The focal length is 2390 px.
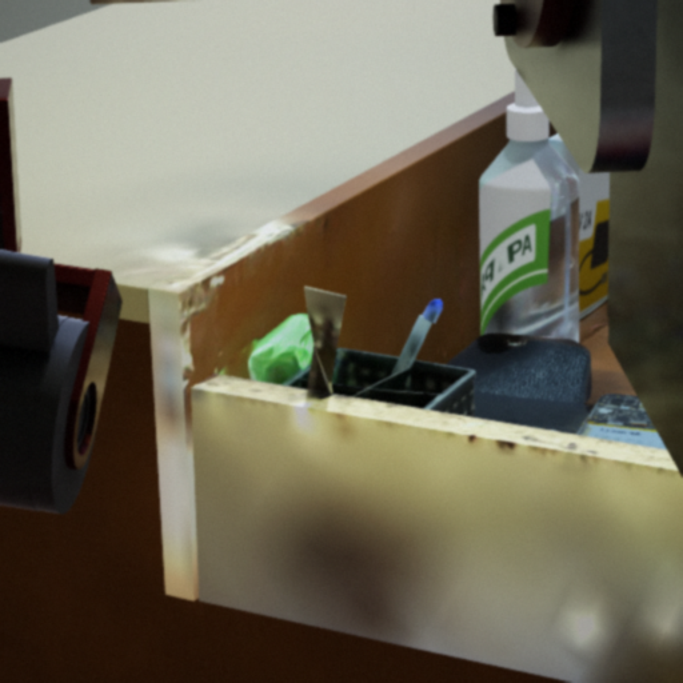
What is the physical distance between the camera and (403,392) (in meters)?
1.23

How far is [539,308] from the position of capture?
1478 millimetres

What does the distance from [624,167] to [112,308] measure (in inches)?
13.40

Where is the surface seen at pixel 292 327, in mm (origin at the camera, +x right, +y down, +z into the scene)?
(-26, -7, 1269)

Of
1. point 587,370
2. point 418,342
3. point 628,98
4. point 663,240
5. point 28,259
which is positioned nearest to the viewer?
point 628,98

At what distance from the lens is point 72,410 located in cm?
92.1

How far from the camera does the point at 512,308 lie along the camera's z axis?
1.48m

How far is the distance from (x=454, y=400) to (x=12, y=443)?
0.38 meters

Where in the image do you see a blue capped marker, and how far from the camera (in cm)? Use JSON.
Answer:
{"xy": [403, 360], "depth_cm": 126.5}

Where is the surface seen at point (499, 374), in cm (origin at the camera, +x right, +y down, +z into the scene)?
(9.6, 2.0, 145.3)

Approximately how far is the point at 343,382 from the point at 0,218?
26.3 cm

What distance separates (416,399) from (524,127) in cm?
28.3

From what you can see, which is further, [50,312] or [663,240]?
[50,312]

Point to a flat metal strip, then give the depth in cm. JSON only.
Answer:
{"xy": [326, 308], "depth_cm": 117.0}

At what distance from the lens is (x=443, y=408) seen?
1.23m

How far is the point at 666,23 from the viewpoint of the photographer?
29.09 inches

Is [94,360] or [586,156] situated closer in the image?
[586,156]

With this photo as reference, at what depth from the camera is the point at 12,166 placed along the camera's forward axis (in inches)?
43.24

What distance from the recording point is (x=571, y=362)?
145.3cm

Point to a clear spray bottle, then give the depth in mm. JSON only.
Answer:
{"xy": [511, 284], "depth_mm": 1473}
